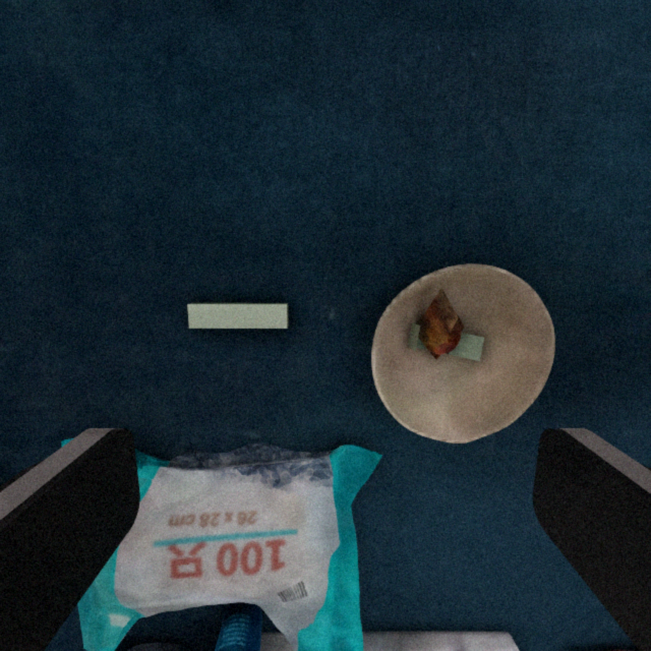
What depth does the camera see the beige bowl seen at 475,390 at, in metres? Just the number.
0.265
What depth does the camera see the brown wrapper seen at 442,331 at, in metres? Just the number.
0.254
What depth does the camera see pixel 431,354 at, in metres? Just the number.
0.278
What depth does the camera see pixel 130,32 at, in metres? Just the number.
0.247
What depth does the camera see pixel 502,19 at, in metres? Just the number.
0.244
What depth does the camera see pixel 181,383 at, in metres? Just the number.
0.295
